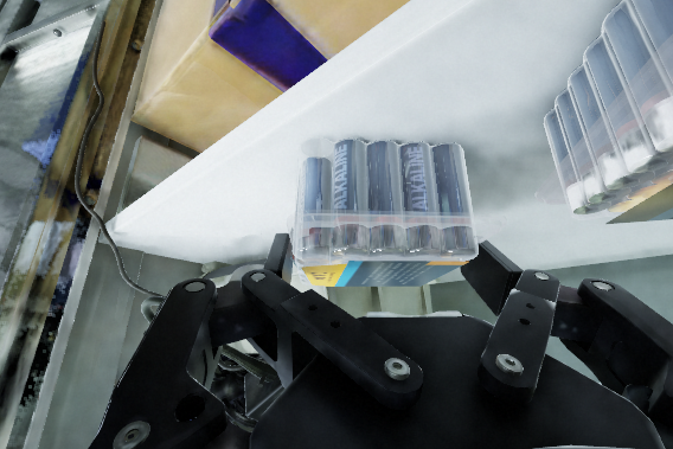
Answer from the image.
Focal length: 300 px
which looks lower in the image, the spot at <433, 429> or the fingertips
In the image, the spot at <433, 429> appears lower than the fingertips.
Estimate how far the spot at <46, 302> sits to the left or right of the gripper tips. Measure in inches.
It comes to 8.8 in to the left.
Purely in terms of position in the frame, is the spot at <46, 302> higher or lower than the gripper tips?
The spot at <46, 302> is lower in the frame.
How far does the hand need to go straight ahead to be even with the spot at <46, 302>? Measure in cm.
Still 4.1 cm.
